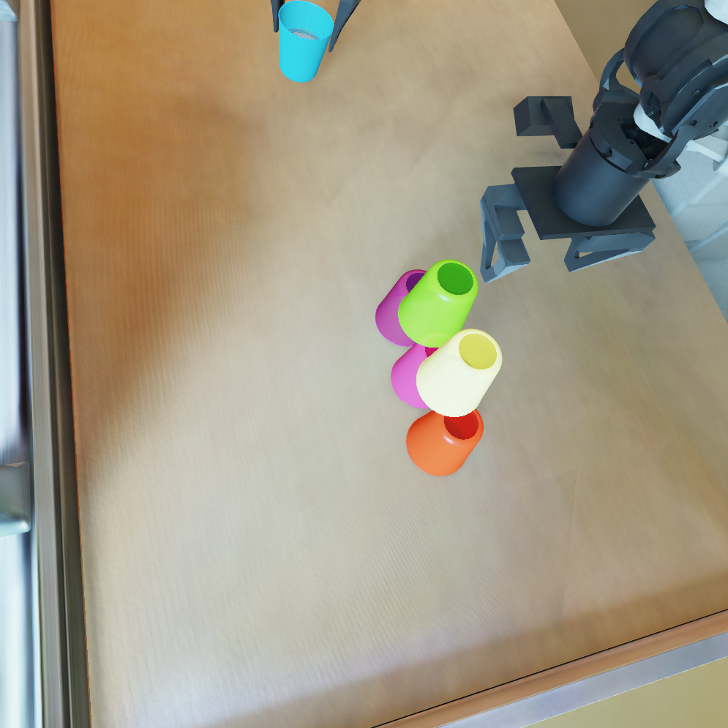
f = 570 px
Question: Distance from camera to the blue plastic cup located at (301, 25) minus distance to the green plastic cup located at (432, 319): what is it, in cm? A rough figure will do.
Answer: 22

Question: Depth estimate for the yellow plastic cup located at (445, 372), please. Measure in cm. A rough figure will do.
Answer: 57

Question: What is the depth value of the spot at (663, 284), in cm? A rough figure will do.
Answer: 88

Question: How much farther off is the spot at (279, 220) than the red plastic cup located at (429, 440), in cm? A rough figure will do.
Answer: 15

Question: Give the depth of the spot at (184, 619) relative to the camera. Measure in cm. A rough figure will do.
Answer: 56

